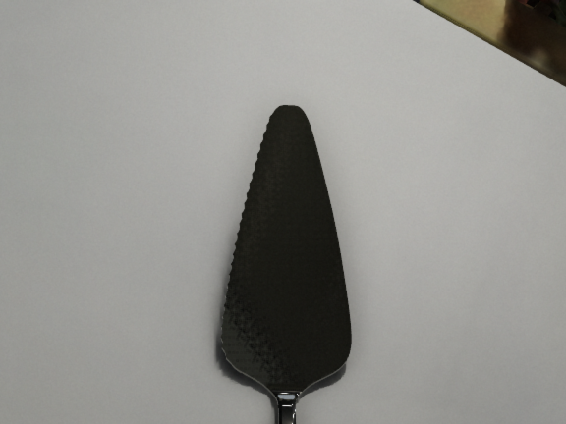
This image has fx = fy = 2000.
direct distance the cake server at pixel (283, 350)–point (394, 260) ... 6 centimeters
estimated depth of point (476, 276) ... 75 centimeters
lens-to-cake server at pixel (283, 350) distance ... 72 centimeters
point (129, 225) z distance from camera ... 75 centimeters
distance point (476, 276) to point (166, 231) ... 12 centimeters
